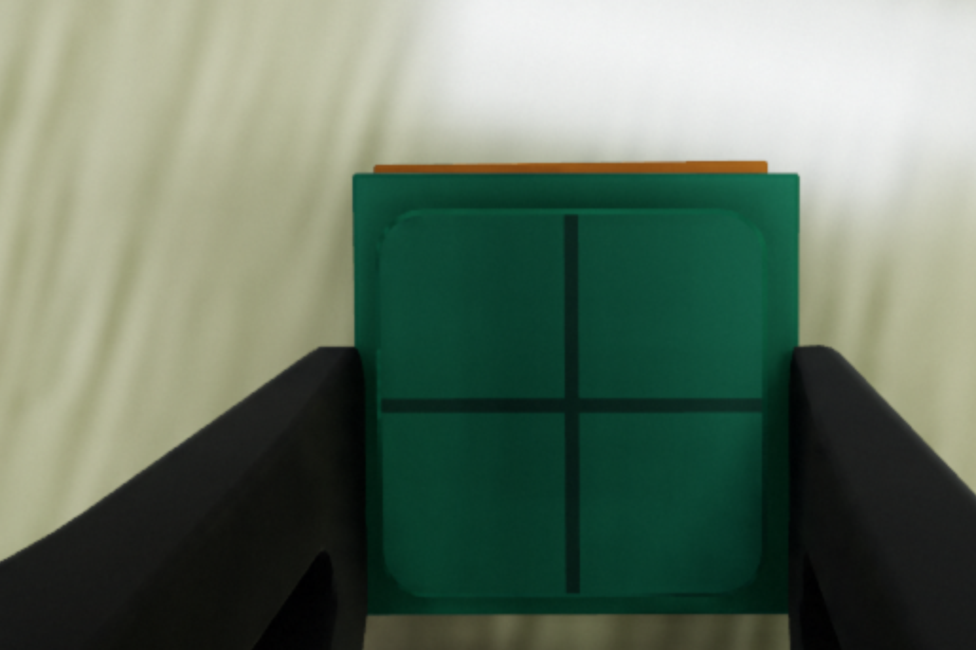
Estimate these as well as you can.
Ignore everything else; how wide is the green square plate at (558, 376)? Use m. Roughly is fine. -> That'd be about 0.03 metres.
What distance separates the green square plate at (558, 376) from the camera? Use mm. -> Around 99 millimetres.
